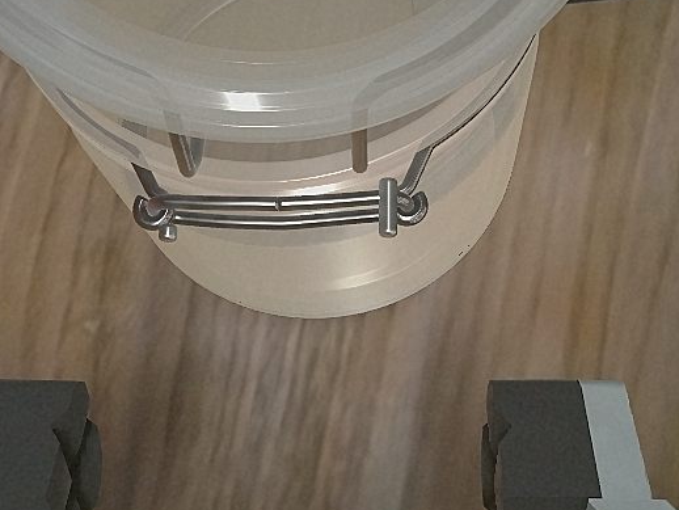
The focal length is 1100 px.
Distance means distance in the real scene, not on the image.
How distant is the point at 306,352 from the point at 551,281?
0.06m

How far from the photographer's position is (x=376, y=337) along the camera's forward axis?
0.849 ft

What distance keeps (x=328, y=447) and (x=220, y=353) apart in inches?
1.33

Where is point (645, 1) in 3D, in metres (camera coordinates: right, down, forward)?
(0.080, -0.066, 0.284)

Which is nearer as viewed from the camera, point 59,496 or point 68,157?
point 59,496

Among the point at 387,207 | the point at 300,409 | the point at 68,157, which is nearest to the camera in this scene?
the point at 387,207

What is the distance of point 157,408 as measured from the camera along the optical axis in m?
0.26

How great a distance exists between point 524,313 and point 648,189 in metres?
0.04

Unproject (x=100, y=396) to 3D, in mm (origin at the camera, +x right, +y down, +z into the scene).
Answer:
(-56, 33, 257)

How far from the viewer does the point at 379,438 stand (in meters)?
0.25

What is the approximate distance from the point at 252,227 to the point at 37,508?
0.167ft

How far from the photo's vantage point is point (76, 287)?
0.27m

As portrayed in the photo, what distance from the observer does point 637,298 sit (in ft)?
0.85

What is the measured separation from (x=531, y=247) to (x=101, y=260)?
10.4cm

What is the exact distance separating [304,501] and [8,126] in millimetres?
120

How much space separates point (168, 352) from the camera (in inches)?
10.22

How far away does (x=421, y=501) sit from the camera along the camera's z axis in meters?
0.25

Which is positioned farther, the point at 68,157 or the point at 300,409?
the point at 68,157

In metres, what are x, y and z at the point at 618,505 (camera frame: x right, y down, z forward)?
(0.027, 0.024, 0.106)

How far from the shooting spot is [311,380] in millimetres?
256

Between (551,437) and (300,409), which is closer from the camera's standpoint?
(551,437)

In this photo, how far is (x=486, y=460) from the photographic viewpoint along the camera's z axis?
12.4 centimetres

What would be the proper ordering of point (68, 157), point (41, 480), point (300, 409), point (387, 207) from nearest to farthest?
point (41, 480) < point (387, 207) < point (300, 409) < point (68, 157)
